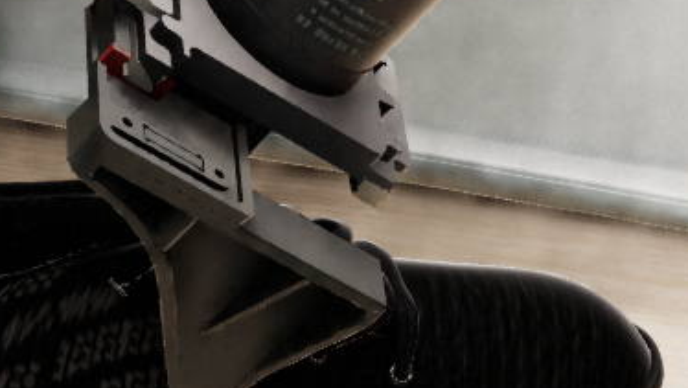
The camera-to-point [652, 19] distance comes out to 1.07 m.
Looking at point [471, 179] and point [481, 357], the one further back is point [471, 179].
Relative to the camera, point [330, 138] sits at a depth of 0.76 m.
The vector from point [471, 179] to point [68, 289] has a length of 0.21 m.
